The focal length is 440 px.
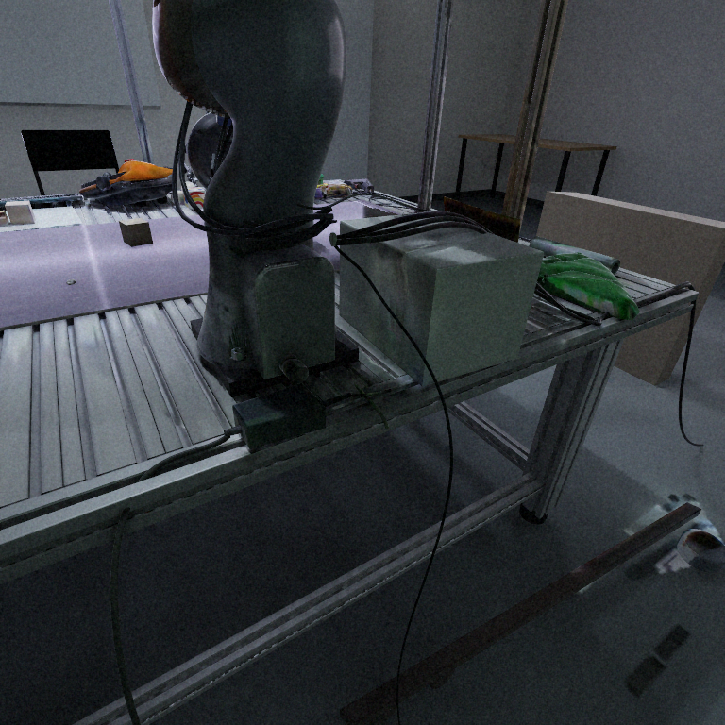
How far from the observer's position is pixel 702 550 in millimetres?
1172

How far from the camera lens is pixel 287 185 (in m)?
0.474

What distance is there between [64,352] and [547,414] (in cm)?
105.9

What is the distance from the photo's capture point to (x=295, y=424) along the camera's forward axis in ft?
1.524

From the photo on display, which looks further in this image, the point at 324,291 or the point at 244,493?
the point at 244,493

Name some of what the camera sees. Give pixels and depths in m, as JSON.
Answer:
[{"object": "power supply brick", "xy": [261, 415], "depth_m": 0.453}, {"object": "small cube", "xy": [133, 236], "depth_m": 1.003}, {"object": "green bag", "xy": [586, 280], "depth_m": 0.783}]

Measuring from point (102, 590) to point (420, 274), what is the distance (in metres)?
1.129

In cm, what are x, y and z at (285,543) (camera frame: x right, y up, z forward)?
(-21.4, -50.2, 121.2)

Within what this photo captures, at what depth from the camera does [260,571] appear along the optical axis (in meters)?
1.137

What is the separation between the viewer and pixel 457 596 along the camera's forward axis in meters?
1.100

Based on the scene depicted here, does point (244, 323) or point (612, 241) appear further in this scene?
point (612, 241)

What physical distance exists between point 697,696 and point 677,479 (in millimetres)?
723

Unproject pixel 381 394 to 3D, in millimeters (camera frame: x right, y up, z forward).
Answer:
(25, -41, 566)

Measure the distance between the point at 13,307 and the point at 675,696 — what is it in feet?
4.883

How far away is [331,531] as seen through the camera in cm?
125.1

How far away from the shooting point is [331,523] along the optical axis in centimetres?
127.4

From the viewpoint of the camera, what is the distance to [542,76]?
71.8 centimetres

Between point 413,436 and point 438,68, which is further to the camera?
point 413,436
